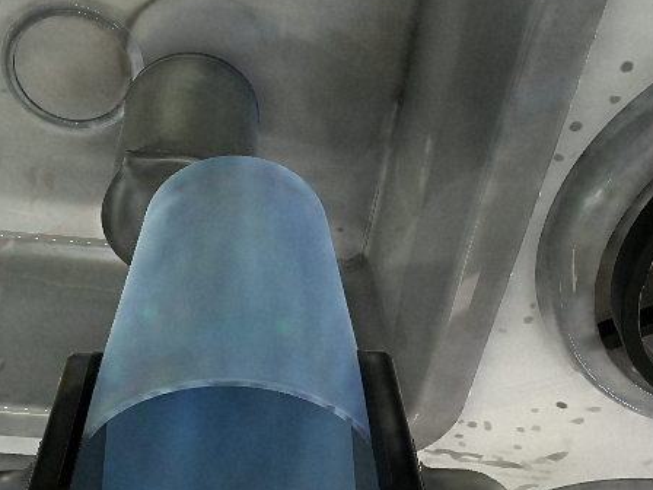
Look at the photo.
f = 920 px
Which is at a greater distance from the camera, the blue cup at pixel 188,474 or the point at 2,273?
The more distant is the point at 2,273.
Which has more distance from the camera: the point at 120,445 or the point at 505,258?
Farther: the point at 505,258
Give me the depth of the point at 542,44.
Close to 21.3 centimeters.
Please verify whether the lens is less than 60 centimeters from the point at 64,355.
Yep.
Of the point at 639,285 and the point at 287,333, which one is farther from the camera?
The point at 639,285 is the farther one.
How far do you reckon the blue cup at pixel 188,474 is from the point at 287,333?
roughly 4.6 centimeters
